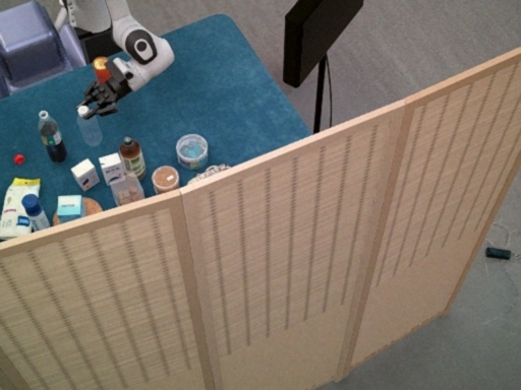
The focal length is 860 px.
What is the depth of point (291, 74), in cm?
171.8
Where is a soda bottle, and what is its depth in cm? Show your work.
Position in the image: (53, 131)
Edges: (41, 139), (61, 133)
Apparent span = sqrt((61 - 41)^2 + (139 - 133)^2) = 21 px
Physical span: about 6.3 cm
Depth = focal length * physical span / apparent span = 860 * 6.3 / 21 = 258.0 cm
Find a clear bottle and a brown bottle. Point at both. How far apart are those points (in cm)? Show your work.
Clear bottle: at (92, 133), depth: about 274.1 cm
Brown bottle: at (135, 163), depth: about 266.7 cm
Difference in the image plane: about 17.9 cm
Depth difference = 274.1 - 266.7 = 7.4 cm
Total distance = sqrt(difference in the image plane^2 + depth difference^2) = sqrt(17.9^2 + 7.4^2) = 19.4 cm
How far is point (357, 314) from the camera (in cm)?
263.7
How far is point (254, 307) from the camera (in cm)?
222.8
